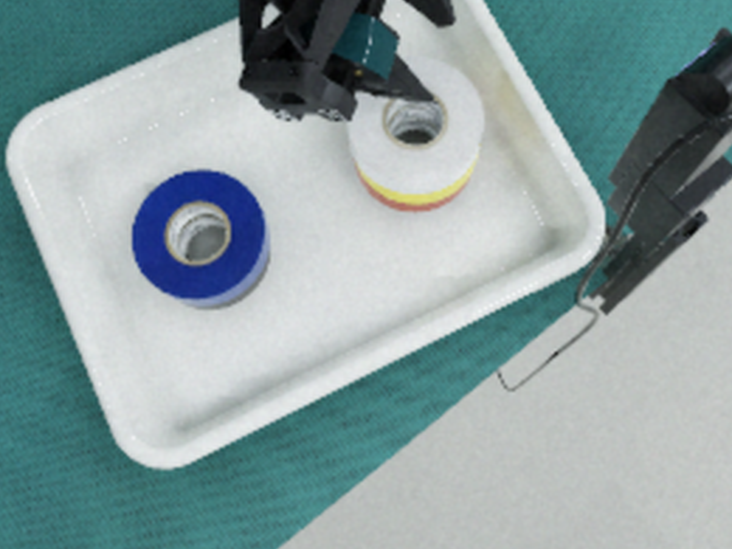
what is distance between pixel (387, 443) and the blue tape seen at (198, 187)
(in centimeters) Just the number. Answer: 18.0
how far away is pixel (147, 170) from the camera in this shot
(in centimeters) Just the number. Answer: 59.8
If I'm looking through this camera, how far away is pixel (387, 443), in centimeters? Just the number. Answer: 55.8
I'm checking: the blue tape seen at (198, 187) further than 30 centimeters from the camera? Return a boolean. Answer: True
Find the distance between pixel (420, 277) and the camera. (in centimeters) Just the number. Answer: 57.6
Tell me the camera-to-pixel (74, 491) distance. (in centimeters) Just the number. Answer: 56.0
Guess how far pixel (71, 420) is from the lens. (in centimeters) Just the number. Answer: 56.9
